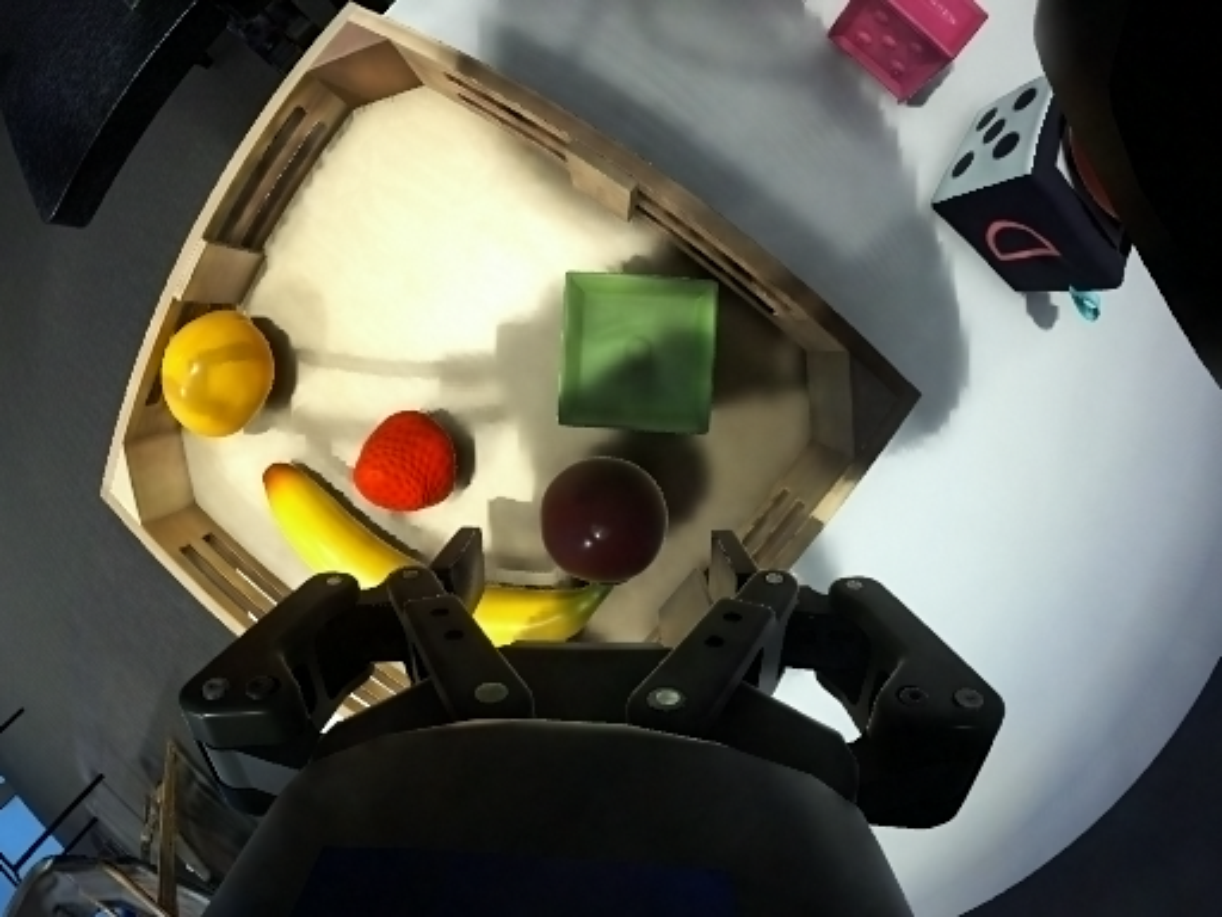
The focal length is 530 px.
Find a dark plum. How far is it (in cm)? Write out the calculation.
Location: (590, 536)
Edge pixels: (539, 519), (667, 519)
Span in the image = 667 − 539 = 128 px
Real span ≈ 5.2 cm
Depth = focal length × real span ÷ span in the image = 530 × 5.2 ÷ 128 = 21.5 cm
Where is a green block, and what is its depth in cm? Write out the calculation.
Location: (657, 335)
Edge pixels: (633, 429), (642, 275)
Span in the image = √((642 − 633)² + (429 − 275)²) = 154 px
Real span ≈ 5.4 cm
Depth = focal length × real span ÷ span in the image = 530 × 5.4 ÷ 154 = 18.6 cm
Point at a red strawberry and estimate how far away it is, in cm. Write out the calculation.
Location: (397, 471)
Edge pixels: (405, 410), (405, 510)
Span in the image = 510 − 410 = 100 px
Real span ≈ 4.1 cm
Depth = focal length × real span ÷ span in the image = 530 × 4.1 ÷ 100 = 21.7 cm
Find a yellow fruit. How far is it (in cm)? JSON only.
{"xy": [218, 352], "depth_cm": 18.5}
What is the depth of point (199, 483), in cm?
24.6
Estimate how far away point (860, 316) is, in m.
0.233
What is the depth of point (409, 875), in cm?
2.3
